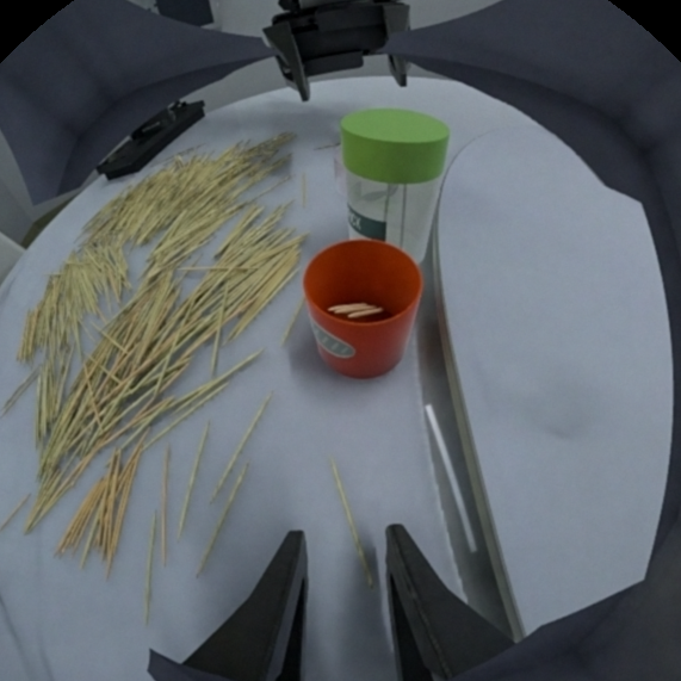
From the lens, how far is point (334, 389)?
147 millimetres

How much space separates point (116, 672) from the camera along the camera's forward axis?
0.068 m

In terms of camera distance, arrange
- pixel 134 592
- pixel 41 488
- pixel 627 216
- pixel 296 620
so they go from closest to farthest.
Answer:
pixel 296 620 → pixel 134 592 → pixel 41 488 → pixel 627 216

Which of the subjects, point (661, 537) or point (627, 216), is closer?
point (661, 537)

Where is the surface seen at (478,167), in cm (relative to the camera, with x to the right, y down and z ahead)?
(10.1, -13.2, 20.3)

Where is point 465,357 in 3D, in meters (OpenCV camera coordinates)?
(0.049, 0.006, 0.120)

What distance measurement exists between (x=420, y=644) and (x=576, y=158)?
1.296 feet

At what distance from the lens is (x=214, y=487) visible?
0.408 ft

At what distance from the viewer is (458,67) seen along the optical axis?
0.011 metres

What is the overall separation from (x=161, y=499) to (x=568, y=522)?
0.566 feet

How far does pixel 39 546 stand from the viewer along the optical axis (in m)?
0.102

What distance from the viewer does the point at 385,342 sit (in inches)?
4.75

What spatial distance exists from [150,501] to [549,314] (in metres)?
0.208

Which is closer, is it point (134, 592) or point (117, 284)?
point (134, 592)

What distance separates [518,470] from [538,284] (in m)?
0.094

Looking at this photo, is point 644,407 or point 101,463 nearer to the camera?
point 644,407

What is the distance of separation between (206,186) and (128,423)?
20.7 centimetres

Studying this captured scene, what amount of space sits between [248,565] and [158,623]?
0.059 metres

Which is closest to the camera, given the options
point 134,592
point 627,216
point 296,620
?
point 296,620

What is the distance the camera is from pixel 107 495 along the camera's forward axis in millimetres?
121

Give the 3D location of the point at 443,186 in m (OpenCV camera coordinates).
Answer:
(0.065, -0.101, 0.186)

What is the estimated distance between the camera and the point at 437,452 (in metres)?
0.128

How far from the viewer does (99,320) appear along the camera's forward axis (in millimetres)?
184
